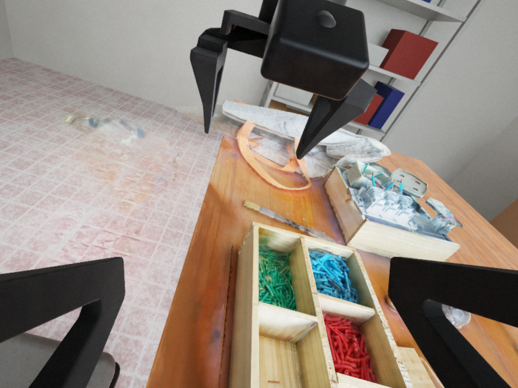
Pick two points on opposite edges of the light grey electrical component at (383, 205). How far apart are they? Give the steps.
True size ≈ 6.4 cm
Edges: (380, 220), (390, 183)
Size in pixels = √((390 - 380)² + (220 - 183)²) = 38 px
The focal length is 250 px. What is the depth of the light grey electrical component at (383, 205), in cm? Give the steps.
Distance = focal length · true size / size in pixels = 250 · 6.4 / 38 = 42.1 cm
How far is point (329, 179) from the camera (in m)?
0.522
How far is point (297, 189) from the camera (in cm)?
48.6
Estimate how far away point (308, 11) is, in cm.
10.8
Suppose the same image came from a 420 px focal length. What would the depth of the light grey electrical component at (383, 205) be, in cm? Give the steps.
Distance = focal length · true size / size in pixels = 420 · 6.4 / 38 = 70.7 cm
